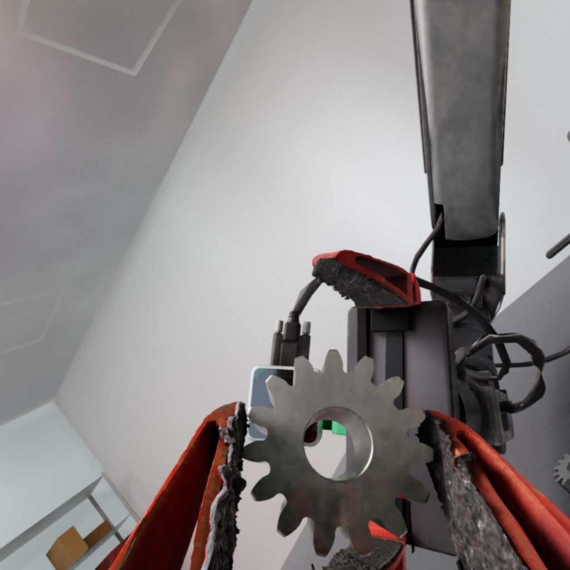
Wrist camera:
Q: What depth would a depth sensor at the camera report for the gear seen at (x=318, y=499)? Round it.
A: The gear seen at (x=318, y=499) is at a depth of 3 inches.
Q: How far is pixel (x=471, y=253) from me, looking through this camera? Round it.
A: Relative to the camera, pixel (x=471, y=253) sits at a depth of 19 inches.
Q: From where this photo was taken, how far away is pixel (x=441, y=273)? Round it.
A: Pixel (x=441, y=273) appears at a camera distance of 19 inches.
